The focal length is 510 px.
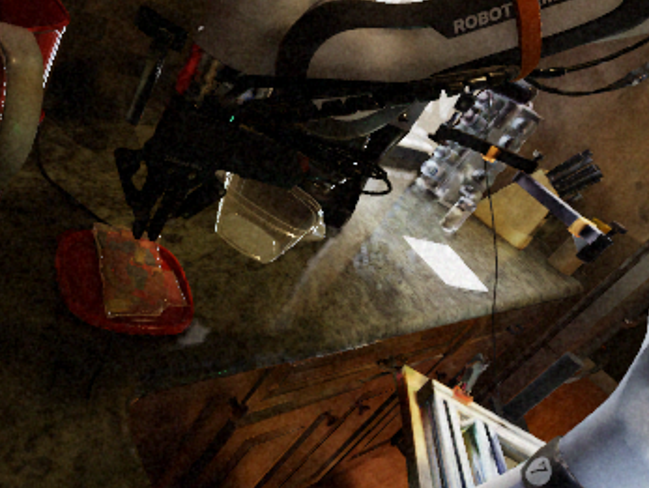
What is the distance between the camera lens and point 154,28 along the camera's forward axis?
728mm

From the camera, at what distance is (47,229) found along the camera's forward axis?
1.768ft

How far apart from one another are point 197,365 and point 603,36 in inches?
17.46

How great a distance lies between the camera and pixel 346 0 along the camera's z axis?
35.2 centimetres

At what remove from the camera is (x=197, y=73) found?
434 mm

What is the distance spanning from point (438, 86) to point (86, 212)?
472 mm

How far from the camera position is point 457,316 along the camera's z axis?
3.405 ft

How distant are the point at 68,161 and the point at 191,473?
552 millimetres

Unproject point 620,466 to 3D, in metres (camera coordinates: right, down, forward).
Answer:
(0.287, 0.228, 0.615)

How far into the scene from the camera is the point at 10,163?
1.172 ft

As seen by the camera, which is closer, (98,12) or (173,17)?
(173,17)

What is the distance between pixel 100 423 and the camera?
0.402 m

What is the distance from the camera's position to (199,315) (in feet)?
1.915

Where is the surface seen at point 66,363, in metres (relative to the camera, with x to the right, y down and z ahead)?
(-0.240, 0.108, 0.423)

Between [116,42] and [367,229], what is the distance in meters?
0.628
